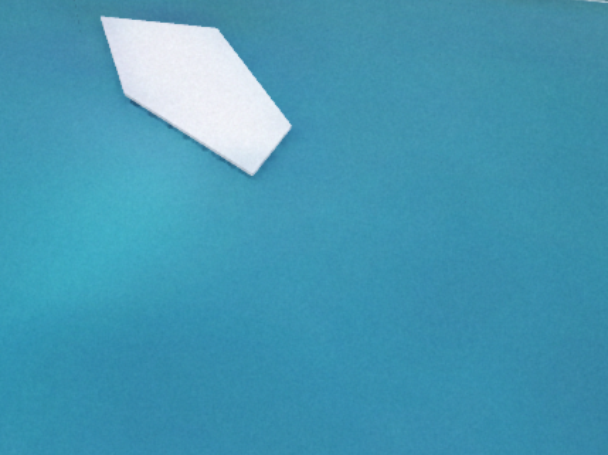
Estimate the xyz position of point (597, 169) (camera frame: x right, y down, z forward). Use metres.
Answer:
(0.076, -0.015, 0.204)

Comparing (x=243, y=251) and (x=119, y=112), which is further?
(x=119, y=112)

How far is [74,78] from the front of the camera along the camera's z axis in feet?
0.704

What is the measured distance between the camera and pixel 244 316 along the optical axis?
0.518 feet

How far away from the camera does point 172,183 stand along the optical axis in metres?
0.186

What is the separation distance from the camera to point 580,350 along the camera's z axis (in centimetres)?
15.8

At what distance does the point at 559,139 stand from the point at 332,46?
73 mm

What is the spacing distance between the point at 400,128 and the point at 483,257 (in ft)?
0.163

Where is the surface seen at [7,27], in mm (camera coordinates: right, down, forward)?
(-85, -58, 231)

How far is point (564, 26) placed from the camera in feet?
0.854

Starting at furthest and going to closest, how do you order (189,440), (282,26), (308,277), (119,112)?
(282,26), (119,112), (308,277), (189,440)

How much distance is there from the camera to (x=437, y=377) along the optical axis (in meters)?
0.150

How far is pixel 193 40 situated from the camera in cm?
23.1

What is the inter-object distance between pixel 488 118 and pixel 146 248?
103 millimetres

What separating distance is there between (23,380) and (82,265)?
30 mm

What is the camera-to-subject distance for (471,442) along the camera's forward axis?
14.0cm

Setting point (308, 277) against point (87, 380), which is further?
point (308, 277)

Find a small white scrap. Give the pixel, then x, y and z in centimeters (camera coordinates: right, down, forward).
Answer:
[240, 121], at (-1.6, -2.7, 20.3)
